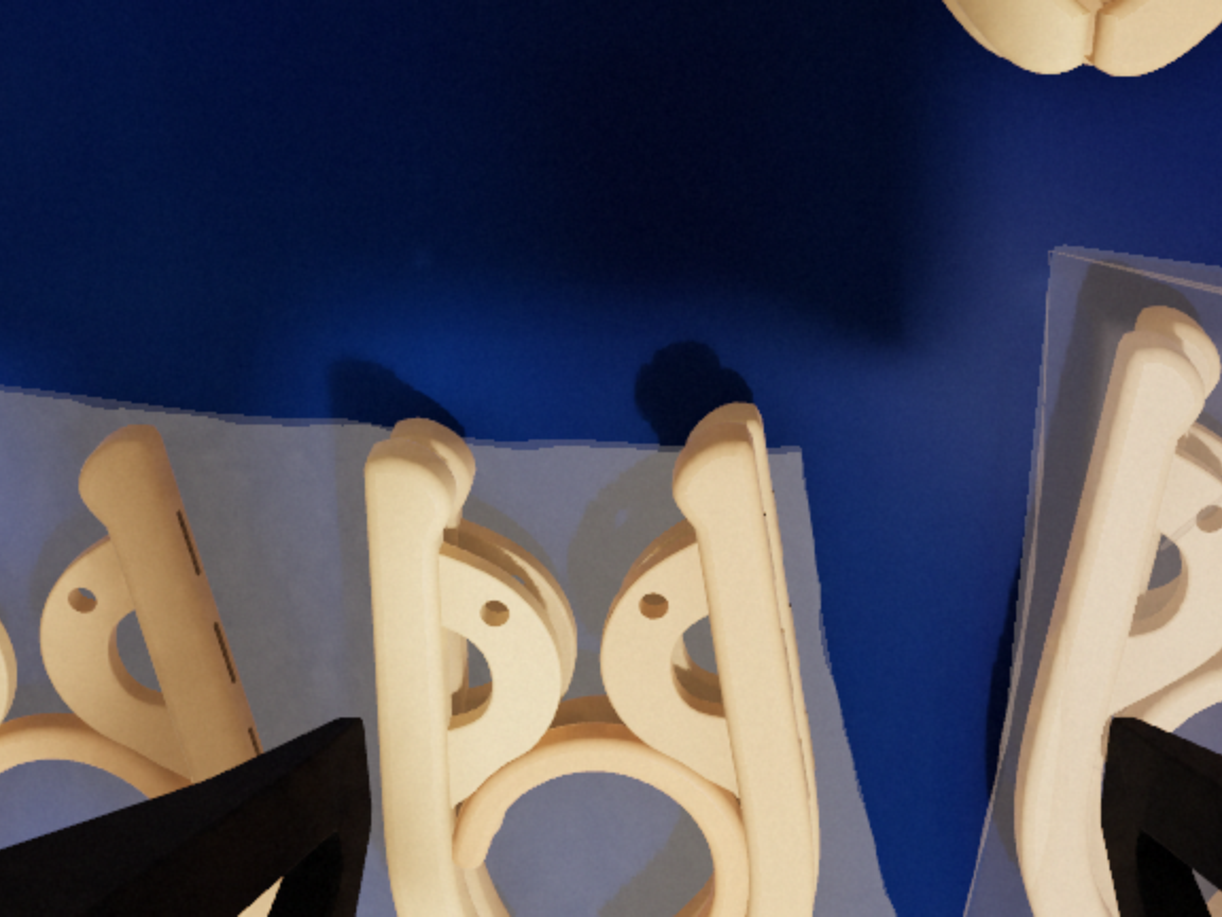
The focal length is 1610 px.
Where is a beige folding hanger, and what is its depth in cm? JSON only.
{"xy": [491, 746], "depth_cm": 25.1}
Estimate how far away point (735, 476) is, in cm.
22.9
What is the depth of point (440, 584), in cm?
23.9
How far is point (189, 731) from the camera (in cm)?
25.8
